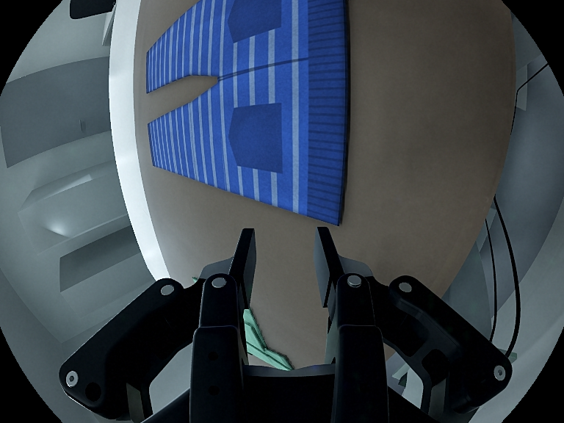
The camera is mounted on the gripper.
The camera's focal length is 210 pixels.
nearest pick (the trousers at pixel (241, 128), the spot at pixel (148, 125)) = trousers at pixel (241, 128)
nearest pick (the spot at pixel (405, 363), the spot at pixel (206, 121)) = spot at pixel (206, 121)
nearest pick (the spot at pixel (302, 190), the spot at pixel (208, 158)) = spot at pixel (302, 190)
